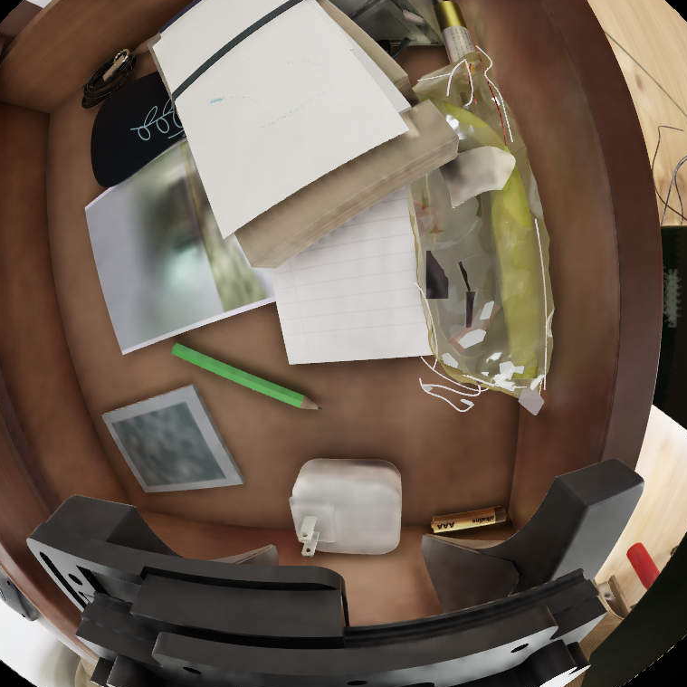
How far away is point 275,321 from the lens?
159 mm

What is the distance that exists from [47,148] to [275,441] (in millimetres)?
290

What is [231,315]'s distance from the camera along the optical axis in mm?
154

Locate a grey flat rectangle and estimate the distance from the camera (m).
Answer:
(186, 458), 0.186 m

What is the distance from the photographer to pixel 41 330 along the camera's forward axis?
160 millimetres

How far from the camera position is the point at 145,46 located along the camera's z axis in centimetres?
11.7

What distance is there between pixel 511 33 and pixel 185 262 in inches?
7.08

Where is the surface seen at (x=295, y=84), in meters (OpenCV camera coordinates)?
(-0.016, -0.088, 0.085)

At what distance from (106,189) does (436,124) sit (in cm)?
19.4

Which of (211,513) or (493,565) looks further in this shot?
(211,513)

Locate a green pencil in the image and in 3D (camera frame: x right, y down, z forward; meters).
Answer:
(214, 367), at (-0.068, 0.013, 0.162)

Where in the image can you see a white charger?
[319, 505]

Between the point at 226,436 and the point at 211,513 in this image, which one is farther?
the point at 211,513

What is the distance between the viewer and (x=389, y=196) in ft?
0.398

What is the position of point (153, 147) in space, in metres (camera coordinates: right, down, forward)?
(-0.103, -0.107, 0.133)

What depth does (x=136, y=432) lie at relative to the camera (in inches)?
7.39

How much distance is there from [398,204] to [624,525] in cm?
12.9

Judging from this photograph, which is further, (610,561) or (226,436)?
(610,561)

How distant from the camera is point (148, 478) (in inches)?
7.81

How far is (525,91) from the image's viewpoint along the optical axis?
8.0 cm
